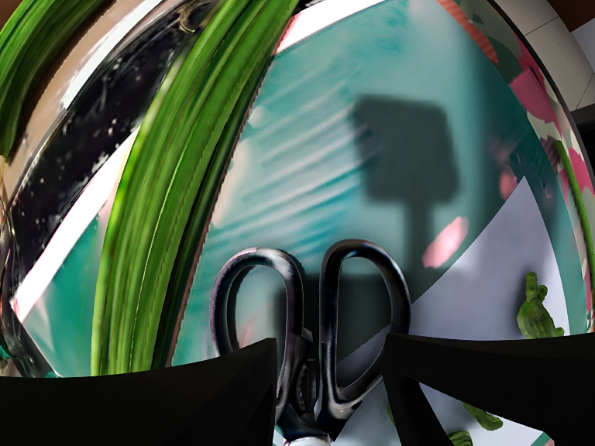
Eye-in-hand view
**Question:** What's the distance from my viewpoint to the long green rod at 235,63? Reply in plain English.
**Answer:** Roughly 8.7 cm.

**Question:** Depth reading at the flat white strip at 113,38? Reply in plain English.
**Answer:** 9.4 cm, roughly.

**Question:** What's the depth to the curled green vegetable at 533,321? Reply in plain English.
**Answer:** The curled green vegetable at 533,321 sits about 9.7 cm away.

